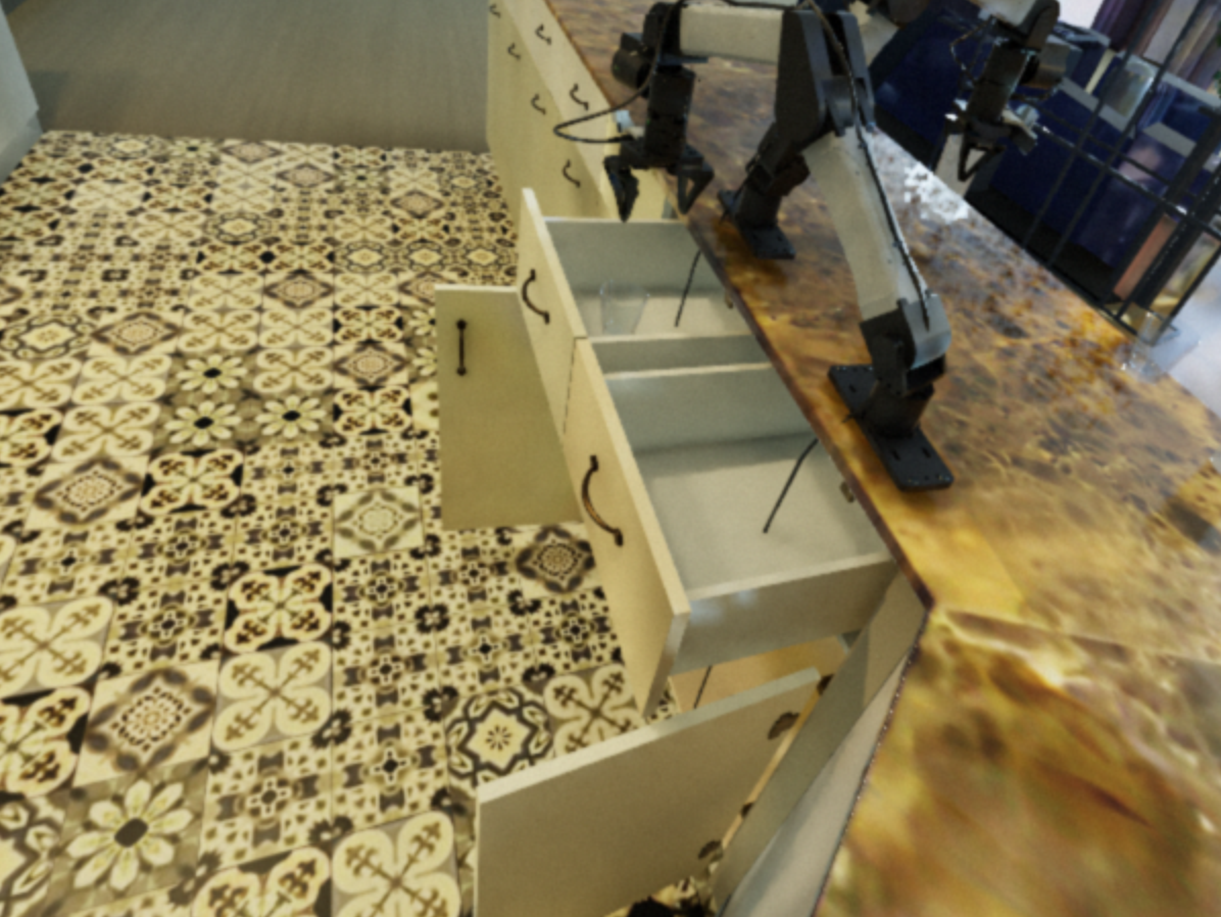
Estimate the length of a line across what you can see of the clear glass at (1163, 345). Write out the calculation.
Physical size ≈ 10.6 cm
Endpoints: (1145, 383), (1177, 318)
Size in the image = √((1177 − 1145)² + (383 − 318)²) = 72 px
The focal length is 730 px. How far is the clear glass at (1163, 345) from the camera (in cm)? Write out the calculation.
Distance from the camera = focal length × physical size ÷ size in the image = 730 × 10.6 ÷ 72 = 107.5 cm
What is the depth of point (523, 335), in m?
1.393
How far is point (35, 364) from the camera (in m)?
1.926
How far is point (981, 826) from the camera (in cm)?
54.4
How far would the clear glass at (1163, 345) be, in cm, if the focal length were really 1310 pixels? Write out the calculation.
Distance from the camera = focal length × physical size ÷ size in the image = 1310 × 10.6 ÷ 72 = 192.9 cm
